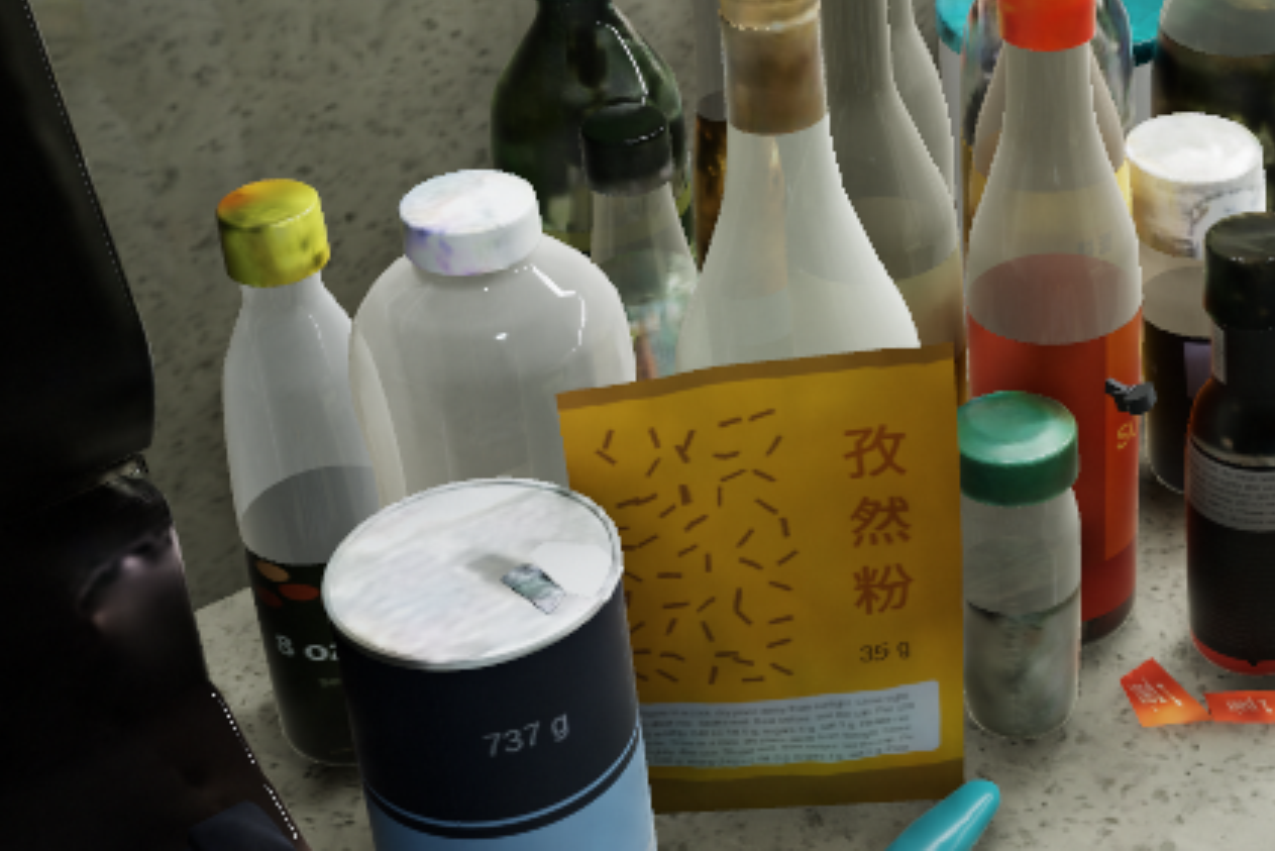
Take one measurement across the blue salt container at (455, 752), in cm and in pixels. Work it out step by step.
Actual size: about 8.1 cm
Edges: (342, 692), (632, 657)
Apparent size = sqrt((632 - 342)^2 + (692 - 657)^2) = 292 px
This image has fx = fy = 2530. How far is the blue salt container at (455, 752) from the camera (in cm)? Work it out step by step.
Depth = focal length * actual size / apparent size = 2530 * 8.1 / 292 = 70.2 cm
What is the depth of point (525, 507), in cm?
73.7
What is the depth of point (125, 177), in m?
0.852
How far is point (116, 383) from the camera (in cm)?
71.5
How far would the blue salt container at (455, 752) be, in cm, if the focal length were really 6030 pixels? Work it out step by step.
Depth = focal length * actual size / apparent size = 6030 * 8.1 / 292 = 167.3 cm
